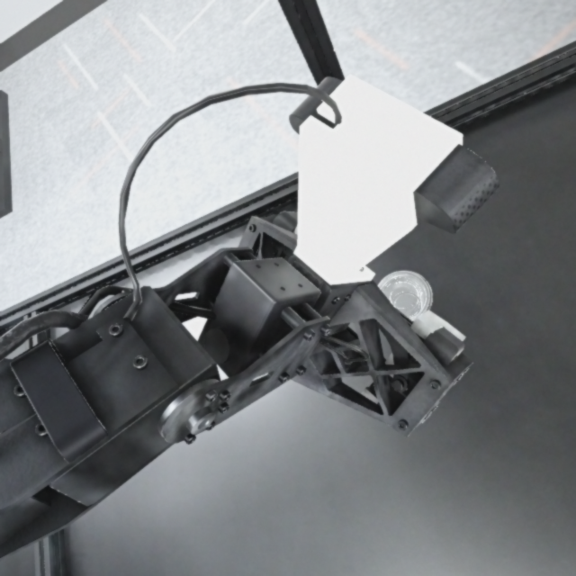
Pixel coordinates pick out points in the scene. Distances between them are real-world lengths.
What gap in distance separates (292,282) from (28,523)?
0.412 ft

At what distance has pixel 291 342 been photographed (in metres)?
0.168

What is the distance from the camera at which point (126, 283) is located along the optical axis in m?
0.513

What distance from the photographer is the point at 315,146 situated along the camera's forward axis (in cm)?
17.7

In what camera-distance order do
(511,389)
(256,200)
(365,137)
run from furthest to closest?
1. (256,200)
2. (511,389)
3. (365,137)

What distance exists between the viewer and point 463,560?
1.072 ft

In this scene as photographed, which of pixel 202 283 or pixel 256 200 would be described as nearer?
pixel 202 283

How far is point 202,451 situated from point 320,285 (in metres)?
0.294

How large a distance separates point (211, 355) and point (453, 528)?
0.868 ft

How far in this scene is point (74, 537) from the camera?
1.489ft

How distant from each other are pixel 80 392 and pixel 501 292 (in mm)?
334

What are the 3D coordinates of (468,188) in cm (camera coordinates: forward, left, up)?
(15.4, -6.3, 3.5)

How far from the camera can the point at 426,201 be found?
0.517ft

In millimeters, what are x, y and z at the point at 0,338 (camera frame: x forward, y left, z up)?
(136, 89, -16)

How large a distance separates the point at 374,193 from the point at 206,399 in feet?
0.311

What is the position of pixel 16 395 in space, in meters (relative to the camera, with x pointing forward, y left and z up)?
(0.133, 0.082, -0.033)

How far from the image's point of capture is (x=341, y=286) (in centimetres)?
20.5

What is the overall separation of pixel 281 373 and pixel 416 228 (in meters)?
0.268

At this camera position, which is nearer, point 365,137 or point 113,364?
point 113,364

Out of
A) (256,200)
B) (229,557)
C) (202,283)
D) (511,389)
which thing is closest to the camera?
(202,283)

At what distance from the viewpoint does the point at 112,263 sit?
0.499 meters

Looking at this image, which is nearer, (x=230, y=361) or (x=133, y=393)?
(x=133, y=393)

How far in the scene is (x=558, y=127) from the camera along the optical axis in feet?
1.245
